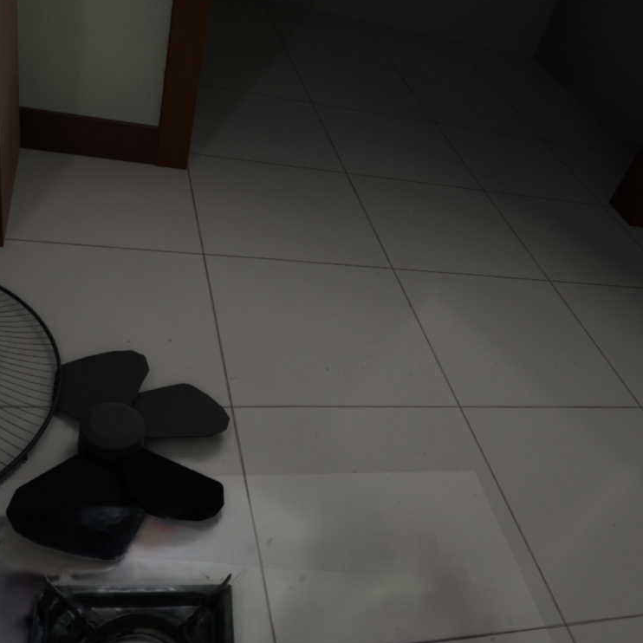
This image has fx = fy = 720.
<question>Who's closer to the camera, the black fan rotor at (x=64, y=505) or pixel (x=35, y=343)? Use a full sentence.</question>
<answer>Looking at the black fan rotor at (x=64, y=505) and pixel (x=35, y=343), what sits nearer the lens is the black fan rotor at (x=64, y=505).</answer>
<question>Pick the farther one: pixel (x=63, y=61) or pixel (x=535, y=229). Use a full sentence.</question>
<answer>Depth comparison of pixel (x=63, y=61) and pixel (x=535, y=229): the farther is pixel (x=535, y=229).</answer>
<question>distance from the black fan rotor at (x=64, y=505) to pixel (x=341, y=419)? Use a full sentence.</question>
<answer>The 3D distance between the black fan rotor at (x=64, y=505) and pixel (x=341, y=419) comes to 0.45m.</answer>
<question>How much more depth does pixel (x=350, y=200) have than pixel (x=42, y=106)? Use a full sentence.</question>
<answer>Compared with pixel (x=42, y=106), pixel (x=350, y=200) is farther from the lens by 0.23m.</answer>
